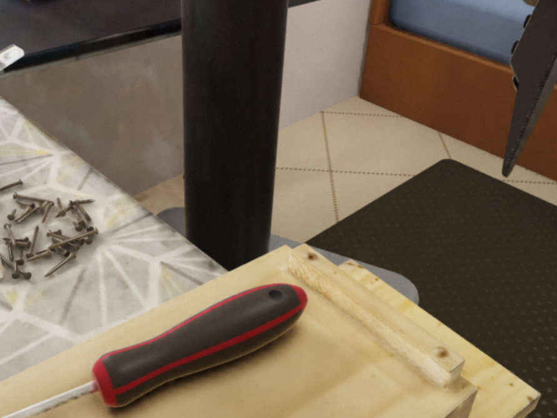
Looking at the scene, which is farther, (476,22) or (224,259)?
(476,22)

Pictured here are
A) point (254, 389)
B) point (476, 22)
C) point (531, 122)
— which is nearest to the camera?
point (531, 122)

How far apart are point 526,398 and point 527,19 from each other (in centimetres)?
23.0

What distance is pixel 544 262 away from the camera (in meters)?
1.717

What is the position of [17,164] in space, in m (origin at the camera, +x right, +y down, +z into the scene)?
(-0.236, -0.040, 0.575)

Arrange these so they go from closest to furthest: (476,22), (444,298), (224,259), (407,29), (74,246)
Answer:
(74,246) < (224,259) < (444,298) < (476,22) < (407,29)

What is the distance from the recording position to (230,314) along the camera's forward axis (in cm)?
29.5

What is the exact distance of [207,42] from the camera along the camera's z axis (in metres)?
0.747

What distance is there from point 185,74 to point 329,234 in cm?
101.2

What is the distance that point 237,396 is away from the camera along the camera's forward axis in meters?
0.289

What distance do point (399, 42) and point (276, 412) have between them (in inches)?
84.44

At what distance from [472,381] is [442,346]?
8.1 cm

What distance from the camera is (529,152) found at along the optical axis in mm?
2096

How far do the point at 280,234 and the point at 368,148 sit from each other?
1.929 ft

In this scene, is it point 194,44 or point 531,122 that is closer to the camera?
point 531,122

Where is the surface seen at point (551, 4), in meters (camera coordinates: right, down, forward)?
(0.090, -0.067, 0.211)

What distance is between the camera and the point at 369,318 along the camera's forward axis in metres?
0.324

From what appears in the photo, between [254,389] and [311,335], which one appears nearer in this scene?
[254,389]

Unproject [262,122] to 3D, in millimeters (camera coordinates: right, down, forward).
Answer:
(-21, -110, 816)

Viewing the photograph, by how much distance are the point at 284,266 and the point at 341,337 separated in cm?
6.0

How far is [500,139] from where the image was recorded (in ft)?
7.053

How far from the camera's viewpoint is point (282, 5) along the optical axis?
0.751 metres

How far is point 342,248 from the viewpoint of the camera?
5.596ft
